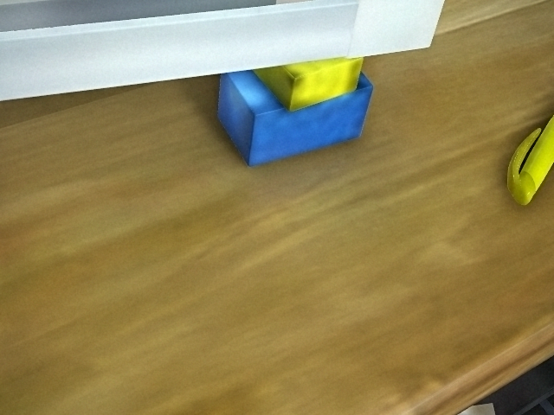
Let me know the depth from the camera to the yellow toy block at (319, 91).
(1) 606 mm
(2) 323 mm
(2)
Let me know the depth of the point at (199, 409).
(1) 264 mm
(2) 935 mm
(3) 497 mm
(1)
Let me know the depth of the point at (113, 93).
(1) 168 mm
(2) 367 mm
(2)
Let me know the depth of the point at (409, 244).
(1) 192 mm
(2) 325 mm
(2)
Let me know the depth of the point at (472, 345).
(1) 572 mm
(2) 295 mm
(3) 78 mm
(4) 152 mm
(2)
